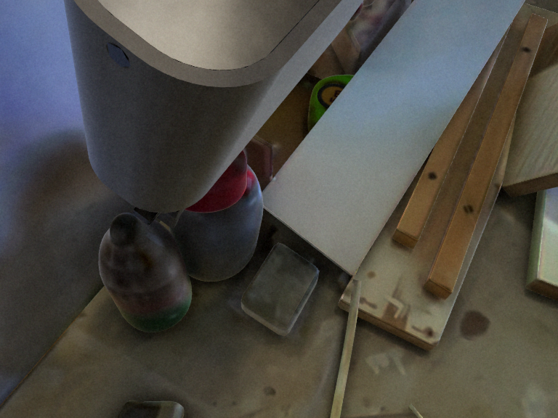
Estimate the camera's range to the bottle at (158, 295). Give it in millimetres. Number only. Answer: 297
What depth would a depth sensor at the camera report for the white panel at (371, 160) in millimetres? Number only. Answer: 383
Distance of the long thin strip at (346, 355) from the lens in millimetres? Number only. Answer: 327
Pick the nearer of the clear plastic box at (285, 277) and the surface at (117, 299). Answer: surface at (117, 299)
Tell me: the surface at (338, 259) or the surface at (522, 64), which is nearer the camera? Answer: surface at (338, 259)
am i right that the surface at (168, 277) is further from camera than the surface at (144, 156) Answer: Yes
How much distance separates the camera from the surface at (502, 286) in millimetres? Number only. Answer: 371
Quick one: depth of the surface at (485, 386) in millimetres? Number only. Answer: 329
